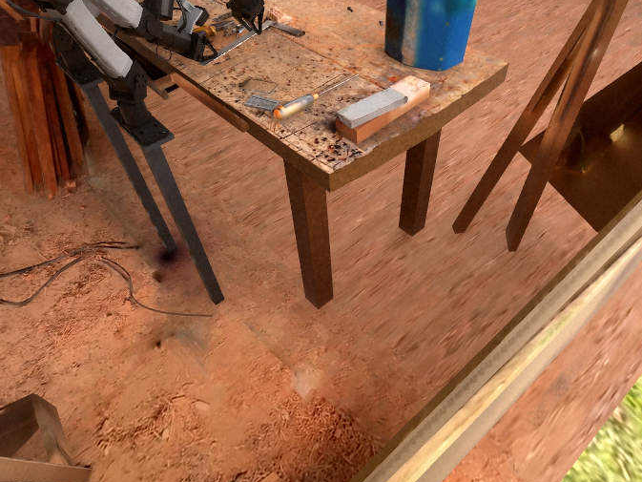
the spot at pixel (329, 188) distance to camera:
106 centimetres
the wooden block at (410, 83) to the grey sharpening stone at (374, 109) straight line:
17 centimetres
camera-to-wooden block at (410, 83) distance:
117 centimetres
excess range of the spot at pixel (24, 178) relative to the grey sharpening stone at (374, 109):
114 centimetres
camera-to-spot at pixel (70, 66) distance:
134 centimetres
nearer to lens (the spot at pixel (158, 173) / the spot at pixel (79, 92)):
The spot at pixel (158, 173)
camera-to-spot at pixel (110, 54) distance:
100 centimetres
